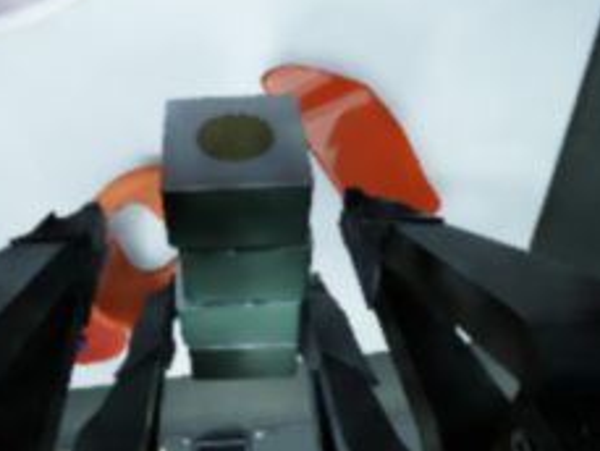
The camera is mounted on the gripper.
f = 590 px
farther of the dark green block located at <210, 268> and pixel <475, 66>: pixel <475, 66>
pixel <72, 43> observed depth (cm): 21
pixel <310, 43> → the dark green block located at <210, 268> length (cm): 11
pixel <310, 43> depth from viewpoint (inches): 9
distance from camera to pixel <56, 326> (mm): 119
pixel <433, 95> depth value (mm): 252
